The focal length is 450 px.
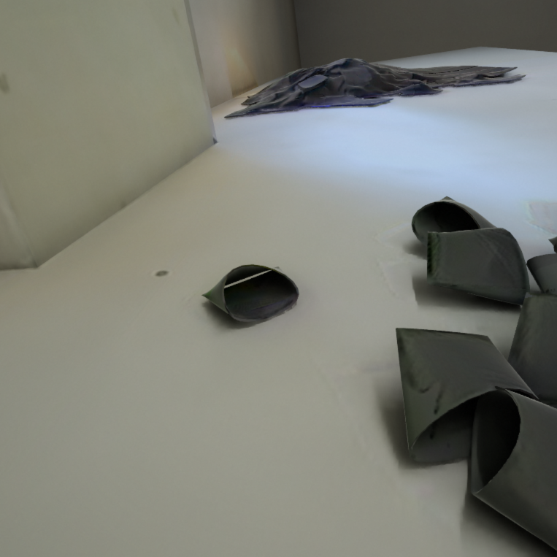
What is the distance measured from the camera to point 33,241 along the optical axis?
0.987 ft

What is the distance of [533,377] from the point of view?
0.14m

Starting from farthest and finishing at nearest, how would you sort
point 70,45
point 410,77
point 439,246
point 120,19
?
point 410,77 → point 120,19 → point 70,45 → point 439,246

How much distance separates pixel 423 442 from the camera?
0.403 ft

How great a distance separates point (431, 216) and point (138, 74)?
1.140 ft

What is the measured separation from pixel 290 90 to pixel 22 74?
0.72 metres

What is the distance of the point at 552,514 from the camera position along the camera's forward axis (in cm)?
9.2

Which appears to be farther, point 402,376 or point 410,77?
point 410,77

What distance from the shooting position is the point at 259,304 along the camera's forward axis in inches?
8.31

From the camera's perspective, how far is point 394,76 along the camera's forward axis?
3.021ft

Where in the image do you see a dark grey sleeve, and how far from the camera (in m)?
(269,298), 0.214 m

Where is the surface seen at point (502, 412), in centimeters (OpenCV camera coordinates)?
(6.1, 3.6, 12.2)

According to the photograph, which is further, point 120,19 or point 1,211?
point 120,19

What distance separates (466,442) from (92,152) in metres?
0.35

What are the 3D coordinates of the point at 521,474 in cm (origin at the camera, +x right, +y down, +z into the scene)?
(5.1, 4.1, 9.5)

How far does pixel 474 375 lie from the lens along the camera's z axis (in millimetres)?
121

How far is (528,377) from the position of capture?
0.14m
